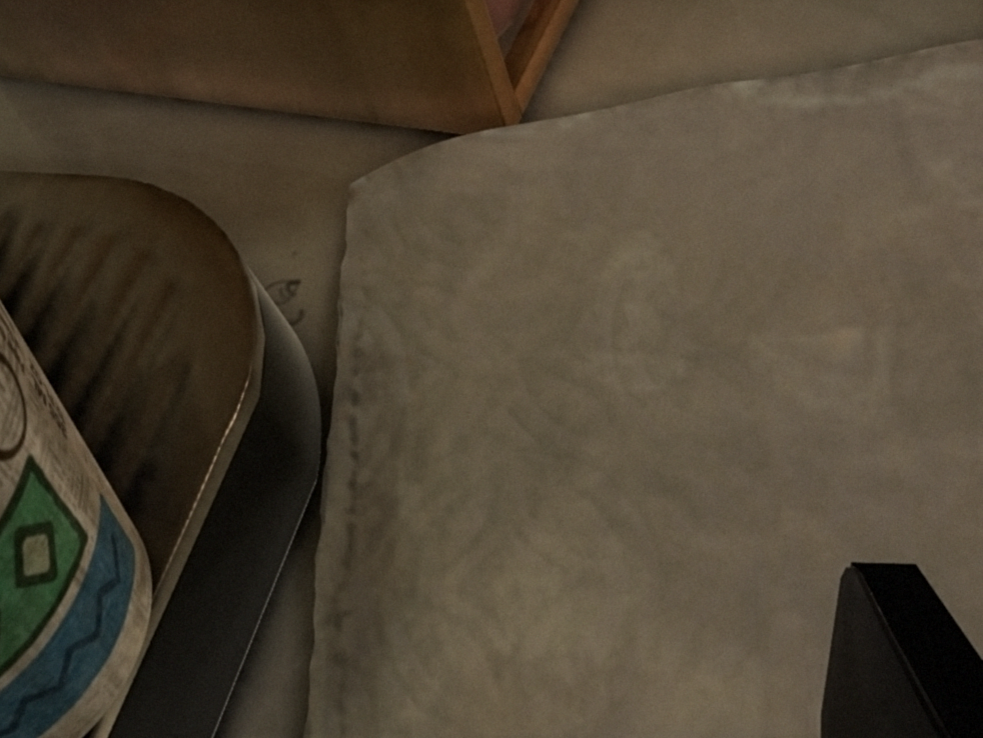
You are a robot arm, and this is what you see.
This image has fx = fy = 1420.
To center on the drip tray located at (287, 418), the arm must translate left.
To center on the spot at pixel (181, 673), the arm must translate left.
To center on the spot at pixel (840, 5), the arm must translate right.
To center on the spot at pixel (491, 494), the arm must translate right.
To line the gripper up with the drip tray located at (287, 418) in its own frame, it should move 1.5cm left and 5.3cm down.
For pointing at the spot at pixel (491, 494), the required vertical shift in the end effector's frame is down.
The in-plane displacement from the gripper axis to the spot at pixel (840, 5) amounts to 11.8cm right and 1.6cm up.
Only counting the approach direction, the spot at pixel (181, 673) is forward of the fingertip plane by 9.2cm.
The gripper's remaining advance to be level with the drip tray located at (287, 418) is 13.6cm.
